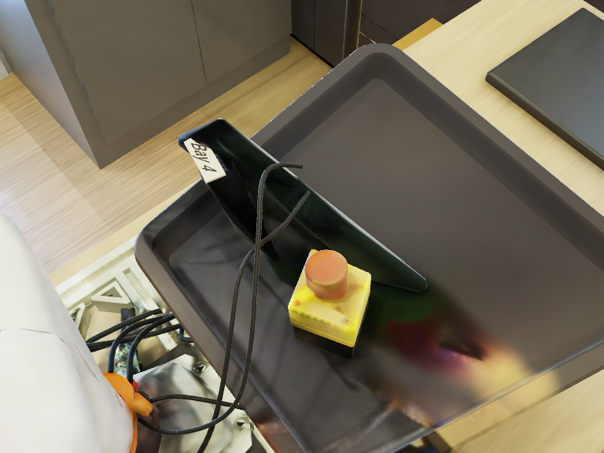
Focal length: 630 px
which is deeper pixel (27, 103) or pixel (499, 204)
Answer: Pixel (27, 103)
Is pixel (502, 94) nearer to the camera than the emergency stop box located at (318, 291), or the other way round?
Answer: The emergency stop box located at (318, 291)
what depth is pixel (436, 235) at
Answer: Approximately 68.6 cm
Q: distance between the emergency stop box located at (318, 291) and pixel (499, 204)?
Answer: Approximately 26.9 cm
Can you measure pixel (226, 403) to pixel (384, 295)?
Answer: Approximately 19.1 cm
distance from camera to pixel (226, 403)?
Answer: Approximately 60.7 cm
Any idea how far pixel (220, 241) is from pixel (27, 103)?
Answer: Approximately 183.3 cm
